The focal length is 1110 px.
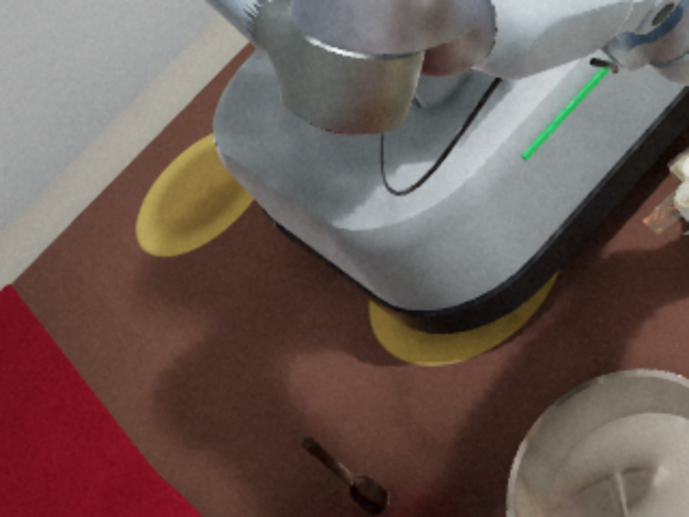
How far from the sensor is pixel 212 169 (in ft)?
6.675

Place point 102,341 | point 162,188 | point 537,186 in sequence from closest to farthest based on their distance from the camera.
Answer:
point 537,186, point 102,341, point 162,188

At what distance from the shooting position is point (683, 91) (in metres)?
1.349

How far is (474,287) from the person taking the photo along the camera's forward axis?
4.319ft

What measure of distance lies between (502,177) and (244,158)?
1.350ft

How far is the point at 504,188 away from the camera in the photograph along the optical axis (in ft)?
4.115

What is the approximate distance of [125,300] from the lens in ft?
6.327

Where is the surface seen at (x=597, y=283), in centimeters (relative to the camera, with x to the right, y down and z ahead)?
(31.6, 3.1, 137.2)

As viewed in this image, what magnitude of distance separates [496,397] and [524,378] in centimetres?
4.2

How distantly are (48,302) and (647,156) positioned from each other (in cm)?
117.6

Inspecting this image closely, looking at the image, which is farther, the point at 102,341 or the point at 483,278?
the point at 102,341

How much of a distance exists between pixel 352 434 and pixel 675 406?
1.453 ft

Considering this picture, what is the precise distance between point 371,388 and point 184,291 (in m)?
0.490

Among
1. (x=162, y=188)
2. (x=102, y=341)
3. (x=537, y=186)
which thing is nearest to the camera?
(x=537, y=186)

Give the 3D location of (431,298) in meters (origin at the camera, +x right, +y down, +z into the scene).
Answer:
(0.106, 0.048, 1.336)

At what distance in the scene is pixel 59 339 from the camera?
196.9cm

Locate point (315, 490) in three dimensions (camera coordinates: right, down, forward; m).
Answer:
(-0.036, 0.294, 1.429)

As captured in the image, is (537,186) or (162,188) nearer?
(537,186)

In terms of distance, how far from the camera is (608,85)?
1.278 metres

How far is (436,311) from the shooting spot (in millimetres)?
1357

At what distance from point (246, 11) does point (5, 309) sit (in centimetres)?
151.3

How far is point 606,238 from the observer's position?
4.622ft

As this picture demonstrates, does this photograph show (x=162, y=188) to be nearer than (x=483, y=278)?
No
